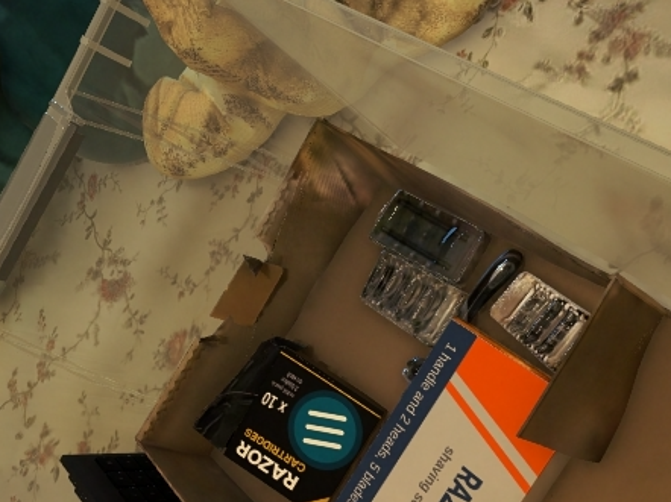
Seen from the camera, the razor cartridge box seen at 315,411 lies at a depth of 64.2 cm.
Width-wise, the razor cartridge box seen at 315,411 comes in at 11.3 cm.
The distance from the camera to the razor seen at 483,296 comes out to 59.8 cm.
